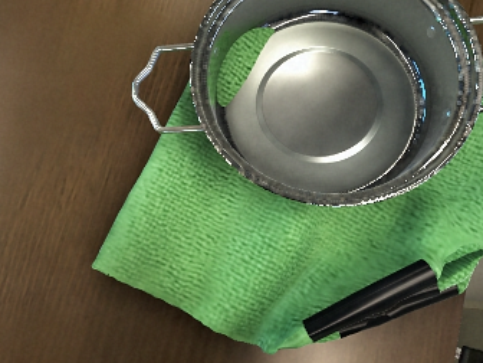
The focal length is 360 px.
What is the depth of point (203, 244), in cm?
15.2
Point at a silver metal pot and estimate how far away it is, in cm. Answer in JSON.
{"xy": [338, 108], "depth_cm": 15.0}
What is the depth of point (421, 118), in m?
0.145
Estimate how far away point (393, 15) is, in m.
0.145
